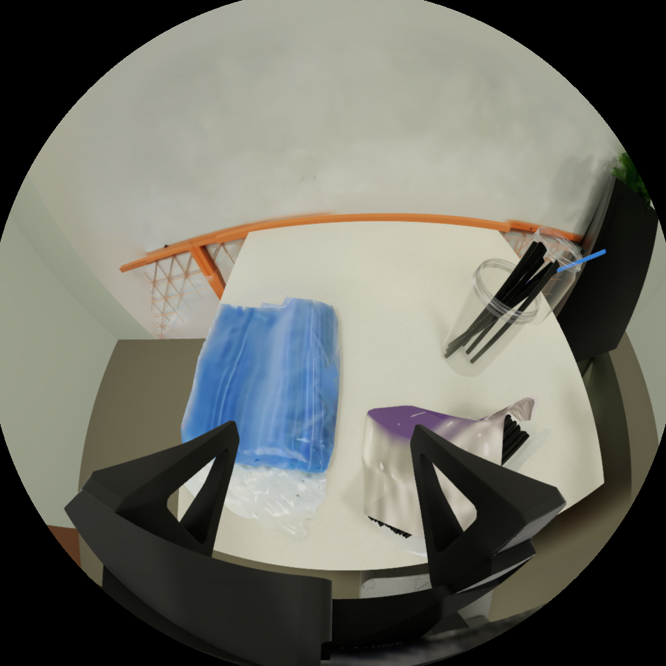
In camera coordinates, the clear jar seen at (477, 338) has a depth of 279 millimetres.
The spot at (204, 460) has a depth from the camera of 73 millimetres.
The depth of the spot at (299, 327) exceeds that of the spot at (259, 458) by 110 millimetres.
